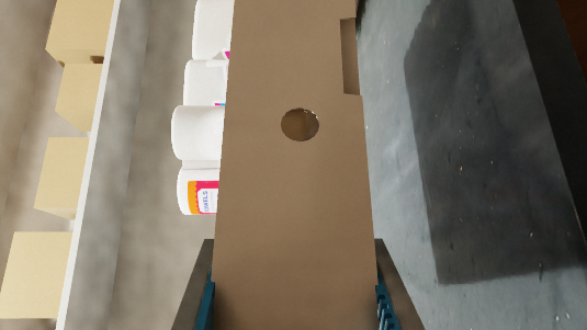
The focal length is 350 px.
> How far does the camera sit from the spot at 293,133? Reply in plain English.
Its depth is about 42.0 cm.
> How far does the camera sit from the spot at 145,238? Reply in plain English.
Its depth is about 113.2 cm.
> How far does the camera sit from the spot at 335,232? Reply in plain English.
Its depth is about 13.1 cm.
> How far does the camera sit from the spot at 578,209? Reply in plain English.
Its depth is about 20.1 cm.
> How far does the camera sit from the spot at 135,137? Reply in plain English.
Its depth is about 124.7 cm.
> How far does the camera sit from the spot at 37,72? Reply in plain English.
Its depth is about 131.5 cm.
